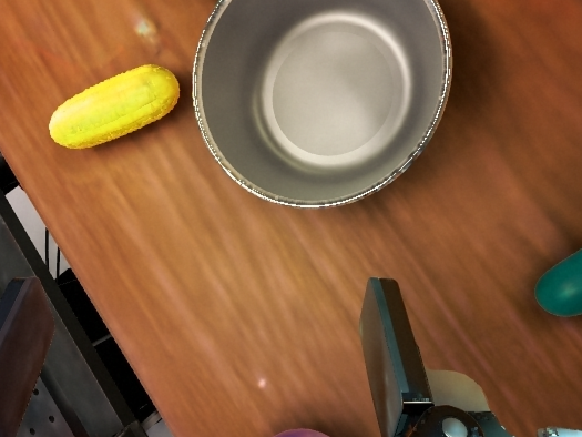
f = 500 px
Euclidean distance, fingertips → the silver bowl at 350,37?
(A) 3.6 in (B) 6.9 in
(B) 6.9 in

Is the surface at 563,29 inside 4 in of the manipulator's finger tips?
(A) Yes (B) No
(B) No

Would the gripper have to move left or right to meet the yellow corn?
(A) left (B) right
(A) left

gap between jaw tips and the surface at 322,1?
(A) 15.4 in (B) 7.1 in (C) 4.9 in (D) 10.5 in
(B) 7.1 in

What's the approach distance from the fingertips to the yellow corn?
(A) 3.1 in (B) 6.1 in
(B) 6.1 in

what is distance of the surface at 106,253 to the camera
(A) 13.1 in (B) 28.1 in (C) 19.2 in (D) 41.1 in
(A) 13.1 in

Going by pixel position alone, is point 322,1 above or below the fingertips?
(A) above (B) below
(A) above

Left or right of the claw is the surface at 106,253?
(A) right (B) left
(B) left

